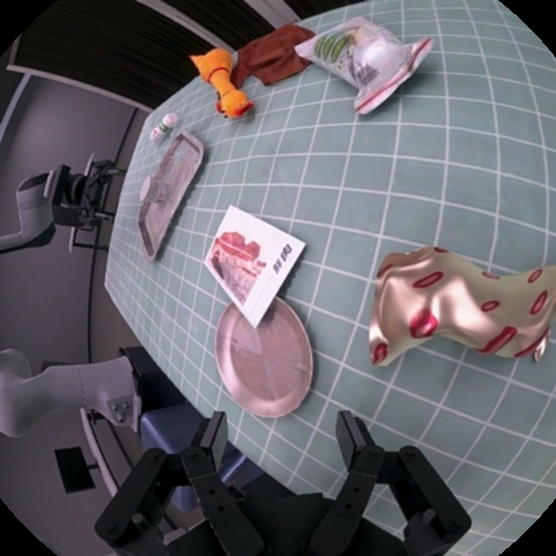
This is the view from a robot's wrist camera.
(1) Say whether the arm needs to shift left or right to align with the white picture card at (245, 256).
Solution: left
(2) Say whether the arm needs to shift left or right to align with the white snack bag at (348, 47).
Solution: right
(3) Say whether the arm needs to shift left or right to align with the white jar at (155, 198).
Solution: left
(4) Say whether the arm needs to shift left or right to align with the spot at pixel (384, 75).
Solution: right
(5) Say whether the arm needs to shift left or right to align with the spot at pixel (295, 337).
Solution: right
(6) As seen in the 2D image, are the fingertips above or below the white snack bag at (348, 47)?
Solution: below
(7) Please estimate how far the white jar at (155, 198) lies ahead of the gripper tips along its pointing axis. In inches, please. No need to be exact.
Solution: 12
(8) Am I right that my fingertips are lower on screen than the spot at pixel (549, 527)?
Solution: no
